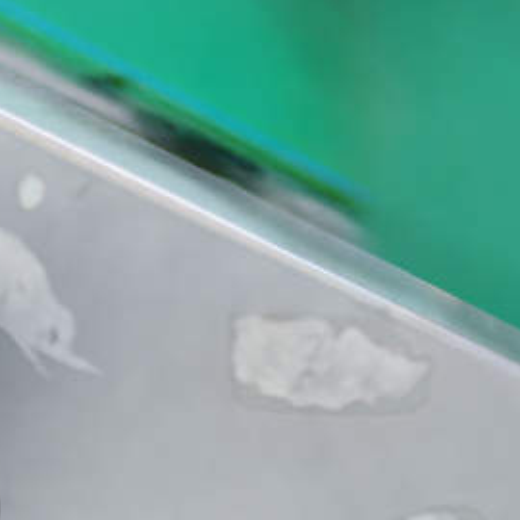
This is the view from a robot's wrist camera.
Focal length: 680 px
Question: camera to the spot at (70, 237) distance pls
[mm] Number only.
Answer: 156

Question: Quick one: lateral offset from the jaws to the spot at (124, 428)? [mm] Number only. Positive means right.
Answer: -47

Question: gripper pushed 100 millimeters where it points... still short of the spot at (124, 428)? Reply YES or NO.
Answer: NO

